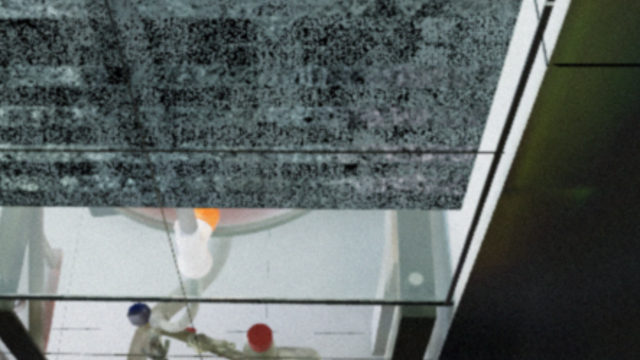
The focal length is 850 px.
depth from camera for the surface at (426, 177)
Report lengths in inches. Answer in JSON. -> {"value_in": 29.9}
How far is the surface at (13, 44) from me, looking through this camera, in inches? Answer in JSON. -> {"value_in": 24.3}
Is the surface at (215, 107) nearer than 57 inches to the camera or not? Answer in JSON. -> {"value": true}
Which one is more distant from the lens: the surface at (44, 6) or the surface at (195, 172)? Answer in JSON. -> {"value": "surface at (195, 172)"}
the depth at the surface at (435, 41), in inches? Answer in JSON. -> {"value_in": 24.4}
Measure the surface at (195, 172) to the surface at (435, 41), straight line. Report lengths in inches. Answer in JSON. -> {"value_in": 10.0}
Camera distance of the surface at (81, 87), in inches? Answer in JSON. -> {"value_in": 25.9}
